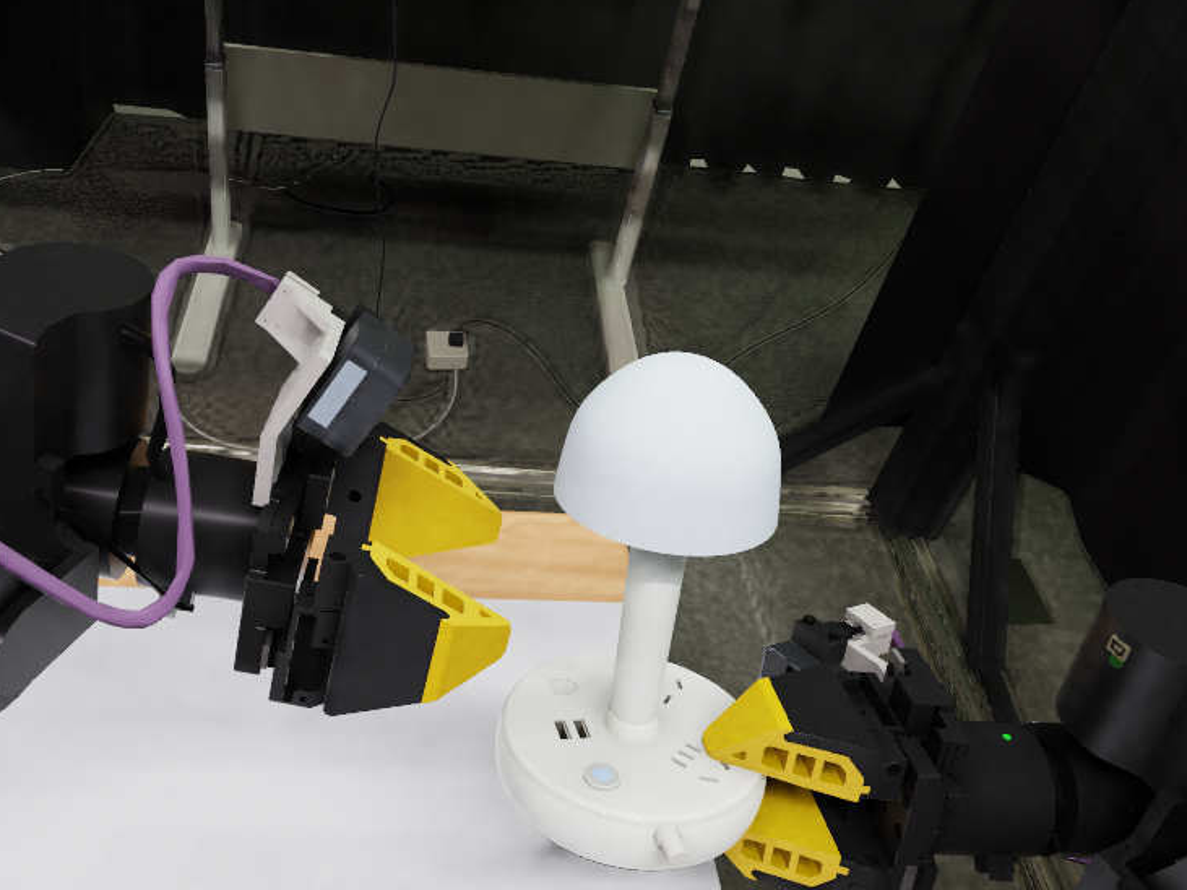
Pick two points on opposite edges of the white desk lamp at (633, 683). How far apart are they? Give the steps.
Actual size ≈ 20.4 cm
Edge pixels: (625, 868), (650, 355)
Apparent size = sqrt((650 - 625)^2 + (868 - 355)^2) = 514 px
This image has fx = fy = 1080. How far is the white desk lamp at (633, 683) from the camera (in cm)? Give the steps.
Depth = focal length * actual size / apparent size = 1080 * 20.4 / 514 = 42.9 cm
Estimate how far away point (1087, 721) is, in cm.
44.5
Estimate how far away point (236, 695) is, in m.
0.622
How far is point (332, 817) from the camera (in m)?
0.573
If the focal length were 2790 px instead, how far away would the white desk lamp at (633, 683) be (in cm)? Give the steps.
Depth = focal length * actual size / apparent size = 2790 * 20.4 / 514 = 110.7 cm
